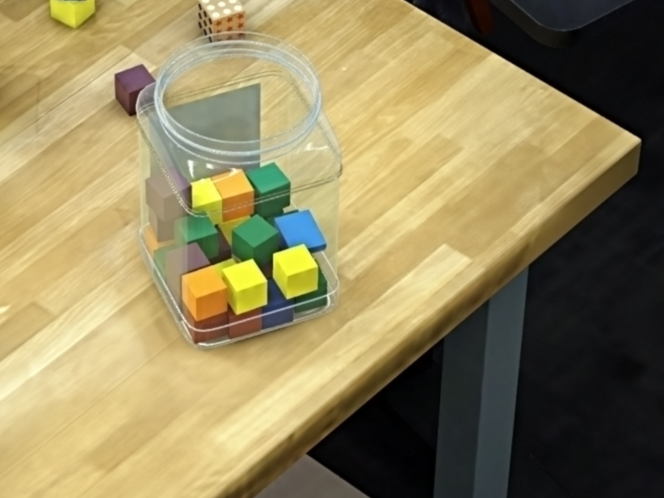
Between pixel (581, 433) and pixel (484, 86), the one more in the foreground is pixel (484, 86).
The estimated distance from pixel (470, 126) to pixel (177, 325) is 1.0 feet.
The distance from the camera to pixel (470, 126) is 8.3 feet.
Pixel (177, 325) has a depth from the camera of 7.7 feet.
The range from the camera to the yellow block at (67, 14) is 8.5 feet.
The yellow block at (67, 14) and the clear jar at (246, 110) sit about 0.9 feet from each other.
